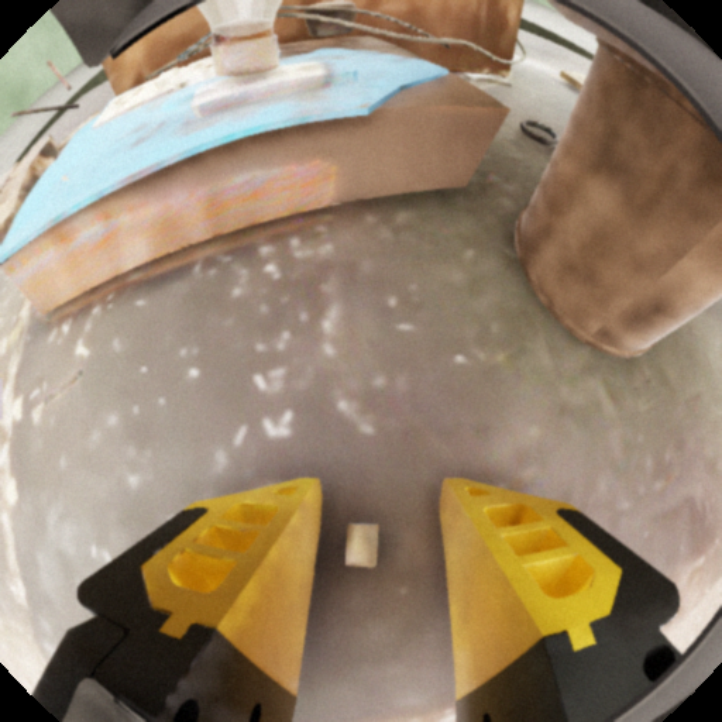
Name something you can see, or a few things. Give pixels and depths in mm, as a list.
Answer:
- blue-topped rectangular block (202, 178): 99 mm

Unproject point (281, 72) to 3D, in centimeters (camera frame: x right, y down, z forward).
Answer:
(-3.4, -12.2, 9.6)

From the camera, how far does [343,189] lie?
0.406 feet

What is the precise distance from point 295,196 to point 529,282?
4.06 inches

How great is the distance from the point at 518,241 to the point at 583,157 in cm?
5.5

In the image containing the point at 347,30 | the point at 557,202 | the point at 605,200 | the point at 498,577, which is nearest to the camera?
the point at 498,577

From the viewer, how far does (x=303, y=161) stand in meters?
0.107

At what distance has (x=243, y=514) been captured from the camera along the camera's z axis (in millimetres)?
69

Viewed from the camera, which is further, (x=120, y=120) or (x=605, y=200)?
(x=120, y=120)

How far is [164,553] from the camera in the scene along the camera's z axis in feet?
0.140

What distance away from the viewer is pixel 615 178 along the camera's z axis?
0.196ft

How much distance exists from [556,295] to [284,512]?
117 mm

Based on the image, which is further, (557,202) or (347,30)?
(347,30)

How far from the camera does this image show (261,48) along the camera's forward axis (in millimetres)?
81

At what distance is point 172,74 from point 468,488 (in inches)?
10.41

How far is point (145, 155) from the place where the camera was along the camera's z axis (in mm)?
86

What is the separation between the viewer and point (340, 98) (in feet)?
0.301

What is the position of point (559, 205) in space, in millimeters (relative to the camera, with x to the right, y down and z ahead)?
(68, -54, 88)
